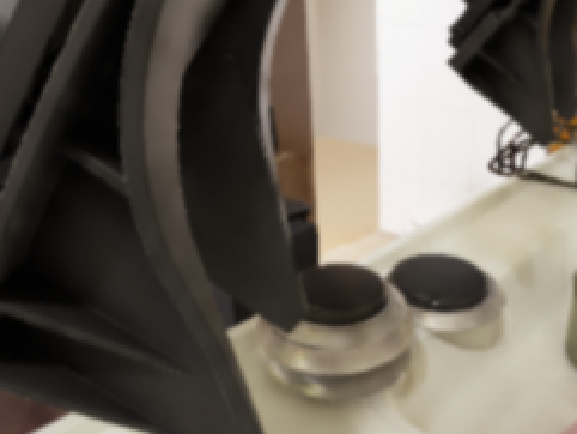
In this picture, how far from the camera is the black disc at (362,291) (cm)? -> 42.3
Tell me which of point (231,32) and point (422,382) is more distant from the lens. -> point (422,382)
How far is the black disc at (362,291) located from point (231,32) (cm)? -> 28.0
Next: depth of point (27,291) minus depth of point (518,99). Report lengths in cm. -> -24.8
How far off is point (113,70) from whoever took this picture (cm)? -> 10.3
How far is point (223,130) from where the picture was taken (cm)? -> 18.6
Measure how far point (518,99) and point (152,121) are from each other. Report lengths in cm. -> 32.7
